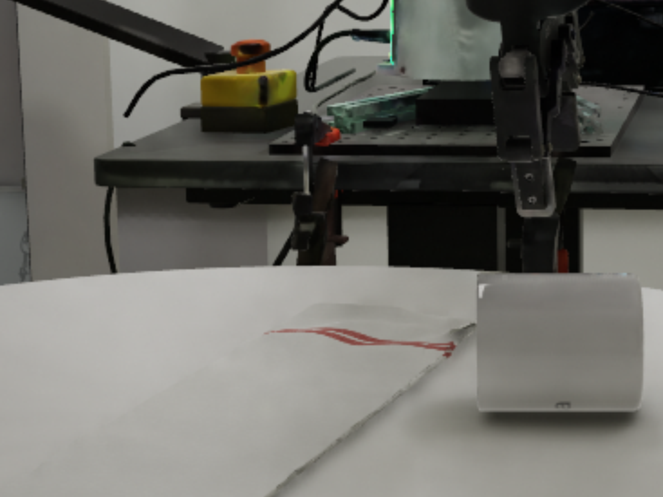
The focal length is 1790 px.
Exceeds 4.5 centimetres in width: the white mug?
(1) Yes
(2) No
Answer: (1)
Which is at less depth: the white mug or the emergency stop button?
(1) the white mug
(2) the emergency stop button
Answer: (1)
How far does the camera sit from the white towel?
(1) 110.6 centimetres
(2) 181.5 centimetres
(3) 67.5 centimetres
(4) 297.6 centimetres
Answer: (1)
